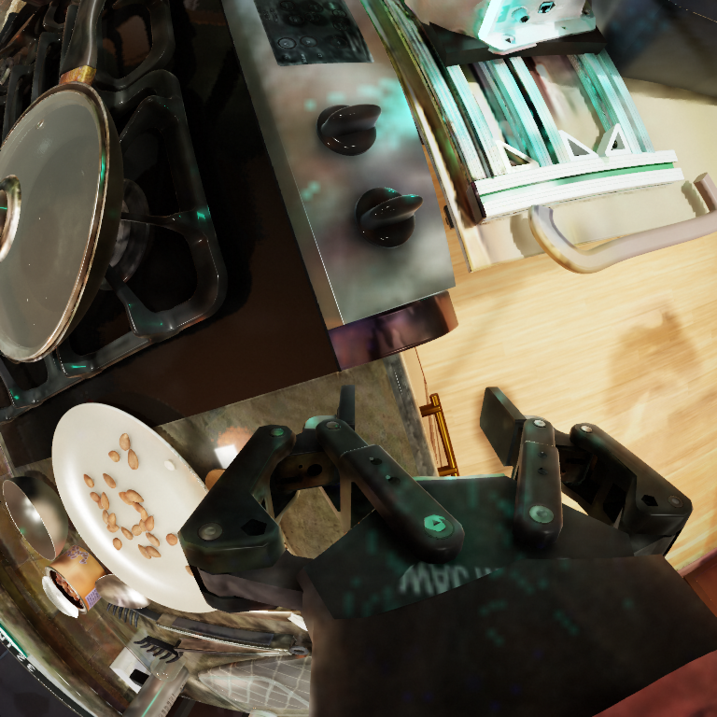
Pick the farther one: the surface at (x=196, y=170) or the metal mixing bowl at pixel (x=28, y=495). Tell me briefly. The metal mixing bowl at pixel (x=28, y=495) is further.
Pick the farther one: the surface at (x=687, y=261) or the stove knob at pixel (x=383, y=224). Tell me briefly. The surface at (x=687, y=261) is further.
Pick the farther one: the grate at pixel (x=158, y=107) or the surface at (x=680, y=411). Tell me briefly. The surface at (x=680, y=411) is further.
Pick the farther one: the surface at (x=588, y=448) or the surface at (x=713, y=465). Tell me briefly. The surface at (x=713, y=465) is further.
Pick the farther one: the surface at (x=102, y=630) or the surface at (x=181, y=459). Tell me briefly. The surface at (x=102, y=630) is further.
